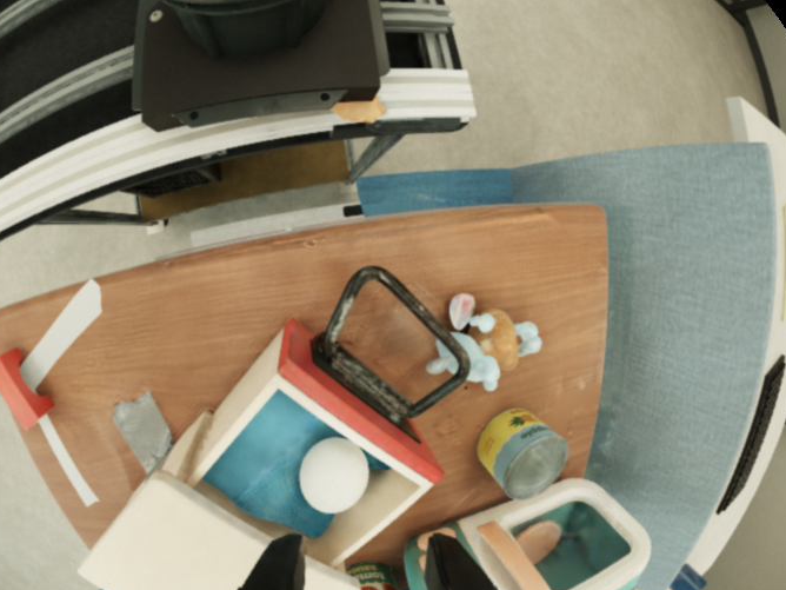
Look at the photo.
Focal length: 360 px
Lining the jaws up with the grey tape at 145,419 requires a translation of 17cm left and 1cm up.
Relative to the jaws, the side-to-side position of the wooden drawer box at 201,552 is 9cm left.
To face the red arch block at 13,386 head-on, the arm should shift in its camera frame up.
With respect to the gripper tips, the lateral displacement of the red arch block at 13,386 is 28cm left.
